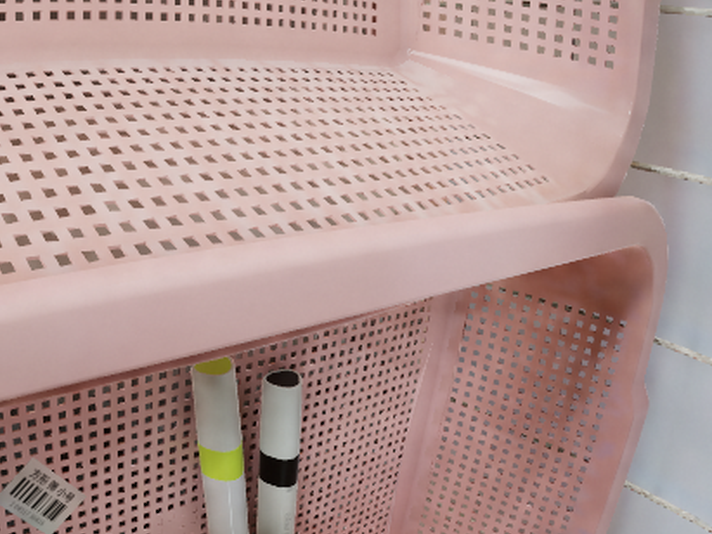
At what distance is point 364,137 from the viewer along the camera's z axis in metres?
0.20

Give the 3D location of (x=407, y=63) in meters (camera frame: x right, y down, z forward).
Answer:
(0.022, -0.078, 0.273)

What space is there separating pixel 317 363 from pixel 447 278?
0.11 metres

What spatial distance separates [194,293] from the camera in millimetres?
115

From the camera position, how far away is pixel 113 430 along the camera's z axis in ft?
0.69

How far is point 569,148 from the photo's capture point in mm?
245

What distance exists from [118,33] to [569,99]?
0.513ft

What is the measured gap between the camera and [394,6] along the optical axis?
267 mm

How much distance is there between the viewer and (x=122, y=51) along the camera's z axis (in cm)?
19.1

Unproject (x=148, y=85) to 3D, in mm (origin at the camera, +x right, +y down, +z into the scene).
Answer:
(-54, -49, 182)

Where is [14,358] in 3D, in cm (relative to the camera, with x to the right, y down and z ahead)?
(-4.9, 1.3, 9.6)

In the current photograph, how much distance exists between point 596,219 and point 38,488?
18.9 centimetres

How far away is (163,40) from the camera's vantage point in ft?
0.66

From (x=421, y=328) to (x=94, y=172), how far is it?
19.2 cm

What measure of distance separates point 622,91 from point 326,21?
4.23 inches

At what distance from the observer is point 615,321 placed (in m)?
0.28

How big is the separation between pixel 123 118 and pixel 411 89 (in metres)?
0.12

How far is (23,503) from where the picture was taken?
0.19m
